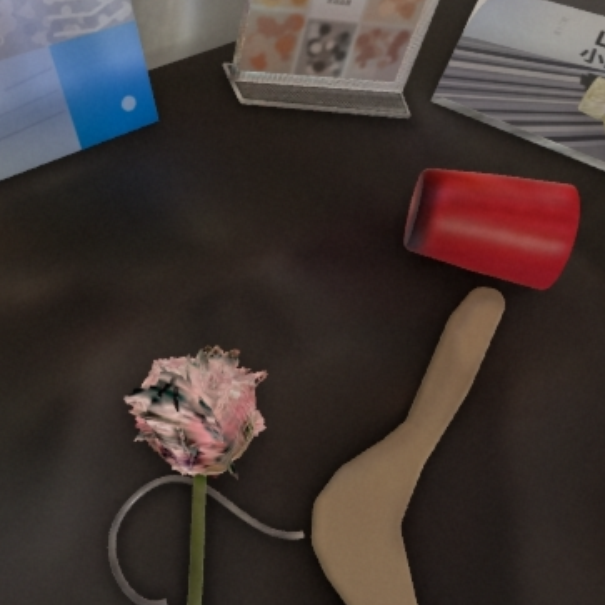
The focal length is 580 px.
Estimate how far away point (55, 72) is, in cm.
37.8
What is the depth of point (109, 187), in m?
0.399
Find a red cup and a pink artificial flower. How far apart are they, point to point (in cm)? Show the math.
Red cup: pixel (487, 242), depth ≈ 37.3 cm
Pink artificial flower: pixel (205, 394), depth ≈ 27.5 cm
Difference in the image plane ≈ 18.4 cm
Depth difference = 37.3 - 27.5 = 9.8 cm
Straight-line distance = √(difference in the image plane² + depth difference²) = √(18.4² + 9.8²) = 20.8 cm
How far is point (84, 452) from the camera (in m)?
0.299
